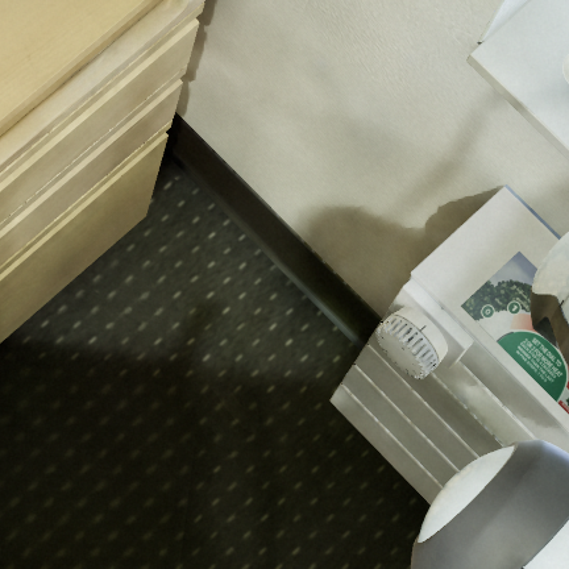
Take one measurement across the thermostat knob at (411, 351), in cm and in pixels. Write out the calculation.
Actual size ≈ 5.9 cm
Edges: (382, 322), (430, 371)
Size in the image = √((430 − 382)² + (371 − 322)²) = 69 px
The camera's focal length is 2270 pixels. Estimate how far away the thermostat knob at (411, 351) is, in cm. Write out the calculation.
Depth = focal length × actual size / size in the image = 2270 × 5.9 / 69 = 194.1 cm
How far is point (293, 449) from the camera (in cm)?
253.1
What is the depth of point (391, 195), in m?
2.22
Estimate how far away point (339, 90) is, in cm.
214.5
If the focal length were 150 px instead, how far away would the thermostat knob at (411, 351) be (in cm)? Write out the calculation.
Depth = focal length × actual size / size in the image = 150 × 5.9 / 69 = 12.8 cm
